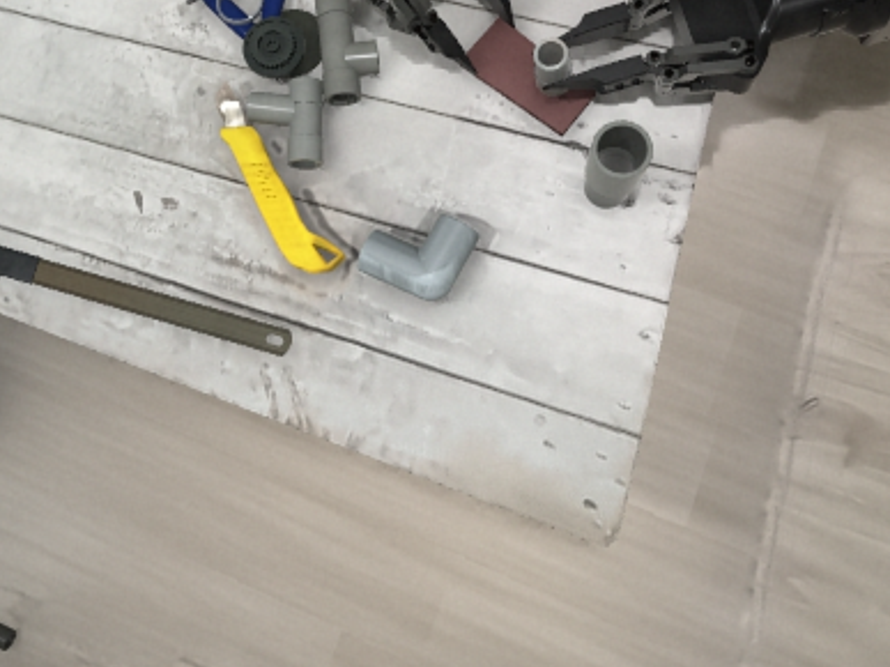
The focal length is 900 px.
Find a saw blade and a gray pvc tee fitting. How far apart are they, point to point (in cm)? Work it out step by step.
Saw blade: pixel (215, 320), depth ≈ 58.4 cm
Gray pvc tee fitting: pixel (330, 14), depth ≈ 59.0 cm
Gap in the image plane ≈ 21.4 cm
Depth gap = 59.0 - 58.4 = 0.6 cm
Total distance = √(gap in the image plane² + depth gap²) = √(21.4² + 0.6²) = 21.4 cm
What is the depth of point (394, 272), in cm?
55.4
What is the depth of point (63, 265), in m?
0.601
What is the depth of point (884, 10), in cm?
51.3
